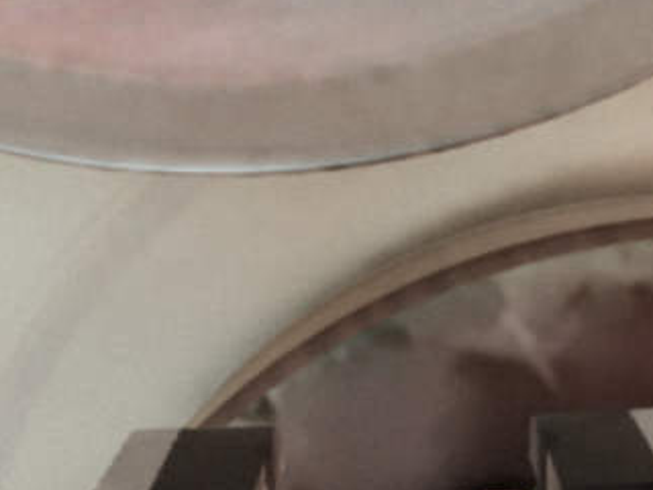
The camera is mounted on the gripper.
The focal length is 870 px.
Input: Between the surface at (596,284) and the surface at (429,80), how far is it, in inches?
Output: About 2.5 in.
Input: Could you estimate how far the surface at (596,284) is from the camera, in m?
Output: About 0.166 m.
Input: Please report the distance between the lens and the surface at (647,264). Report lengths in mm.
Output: About 164 mm.
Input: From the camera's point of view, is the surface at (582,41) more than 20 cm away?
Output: Nope.
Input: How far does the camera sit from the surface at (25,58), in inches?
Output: About 5.2 in.
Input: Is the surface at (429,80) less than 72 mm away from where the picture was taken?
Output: Nope.
